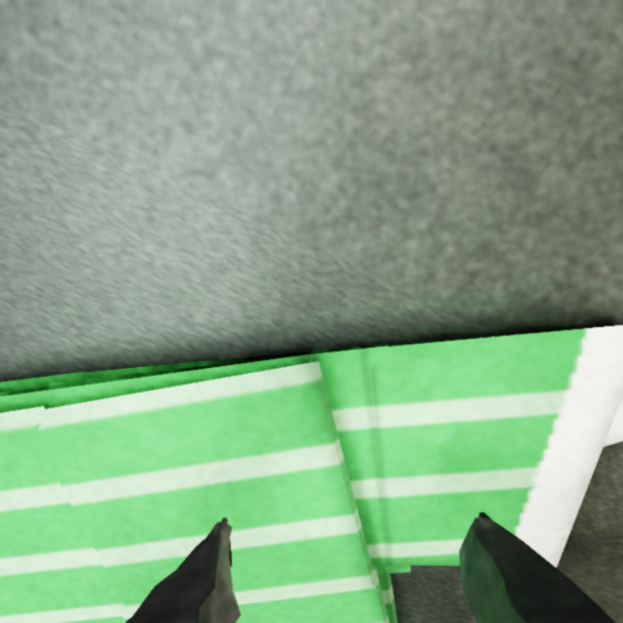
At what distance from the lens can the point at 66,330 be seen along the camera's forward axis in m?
0.158

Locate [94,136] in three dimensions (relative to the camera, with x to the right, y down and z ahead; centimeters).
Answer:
(-4.9, -4.0, 13.3)

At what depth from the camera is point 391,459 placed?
16.4 cm

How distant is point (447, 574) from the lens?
0.653ft

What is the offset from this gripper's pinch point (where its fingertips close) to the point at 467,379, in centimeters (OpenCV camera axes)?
(3.2, -2.7, 3.2)

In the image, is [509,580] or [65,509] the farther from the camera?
[65,509]

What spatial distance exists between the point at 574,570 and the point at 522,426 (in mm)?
76

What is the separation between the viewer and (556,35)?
12.1 centimetres

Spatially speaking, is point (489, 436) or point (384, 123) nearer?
point (384, 123)

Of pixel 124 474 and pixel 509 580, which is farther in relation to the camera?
pixel 124 474

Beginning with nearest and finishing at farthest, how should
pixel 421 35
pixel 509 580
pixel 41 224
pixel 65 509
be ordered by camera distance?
pixel 509 580 → pixel 421 35 → pixel 41 224 → pixel 65 509

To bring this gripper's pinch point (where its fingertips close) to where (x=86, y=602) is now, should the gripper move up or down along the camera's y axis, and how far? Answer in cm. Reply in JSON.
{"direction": "down", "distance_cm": 4.6}

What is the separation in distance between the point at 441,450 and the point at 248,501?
0.180 feet

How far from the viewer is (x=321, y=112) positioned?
13.0 centimetres

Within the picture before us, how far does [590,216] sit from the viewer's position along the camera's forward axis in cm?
13.9

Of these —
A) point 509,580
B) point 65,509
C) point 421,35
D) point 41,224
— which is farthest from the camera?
point 65,509

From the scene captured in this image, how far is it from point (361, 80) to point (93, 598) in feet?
0.556

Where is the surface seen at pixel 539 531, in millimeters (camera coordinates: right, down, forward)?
(68, 66, 175)

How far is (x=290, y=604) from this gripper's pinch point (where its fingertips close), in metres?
0.083

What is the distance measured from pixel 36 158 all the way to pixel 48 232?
18 millimetres

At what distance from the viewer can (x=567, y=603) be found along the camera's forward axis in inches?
3.53

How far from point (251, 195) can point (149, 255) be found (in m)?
0.031

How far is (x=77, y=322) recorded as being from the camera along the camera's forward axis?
6.17 inches

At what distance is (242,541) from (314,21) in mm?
136

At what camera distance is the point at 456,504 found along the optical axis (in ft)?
0.561

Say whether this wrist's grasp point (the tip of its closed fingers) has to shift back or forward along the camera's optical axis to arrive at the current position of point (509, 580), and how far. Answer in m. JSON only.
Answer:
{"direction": "back", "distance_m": 0.023}

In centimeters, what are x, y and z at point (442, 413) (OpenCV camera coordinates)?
(3.5, 2.7, 15.6)
